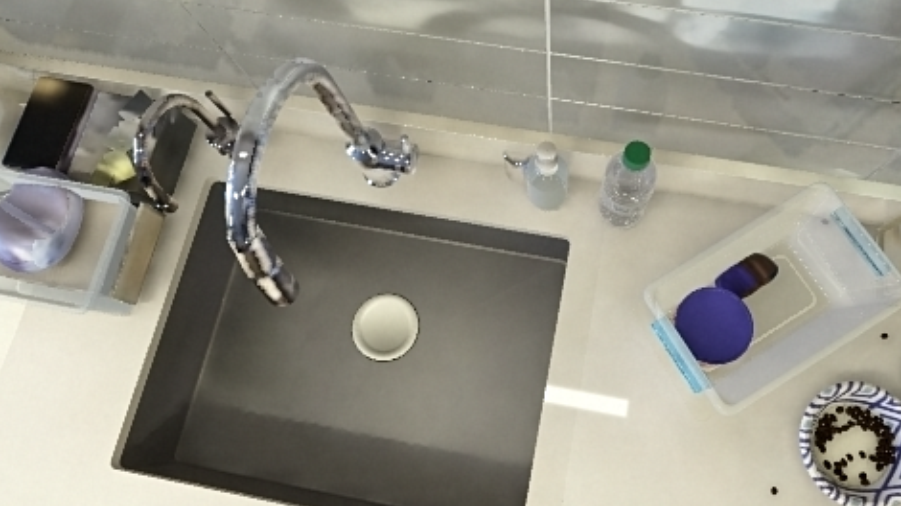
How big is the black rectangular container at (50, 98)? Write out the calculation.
Real size ≈ 13.2 cm
Edge pixels: (33, 168), (69, 80)
Apparent size = √((69 − 33)² + (168 − 80)²) = 95 px
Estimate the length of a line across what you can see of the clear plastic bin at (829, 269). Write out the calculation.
Real size ≈ 30.2 cm
Edge pixels: (663, 367), (870, 235)
Apparent size = √((870 − 663)² + (367 − 235)²) = 246 px
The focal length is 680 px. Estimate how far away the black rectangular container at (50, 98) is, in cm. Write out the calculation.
Distance = focal length × real size ÷ apparent size = 680 × 13.2 ÷ 95 = 94.5 cm
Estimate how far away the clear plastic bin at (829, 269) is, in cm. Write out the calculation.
Distance = focal length × real size ÷ apparent size = 680 × 30.2 ÷ 246 = 83.5 cm
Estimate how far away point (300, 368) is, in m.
1.077
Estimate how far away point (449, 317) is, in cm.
109.2
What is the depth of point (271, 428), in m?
1.052
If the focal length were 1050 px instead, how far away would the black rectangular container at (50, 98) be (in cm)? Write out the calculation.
Distance = focal length × real size ÷ apparent size = 1050 × 13.2 ÷ 95 = 145.9 cm
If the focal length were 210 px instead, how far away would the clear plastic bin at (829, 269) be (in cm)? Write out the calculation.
Distance = focal length × real size ÷ apparent size = 210 × 30.2 ÷ 246 = 25.8 cm
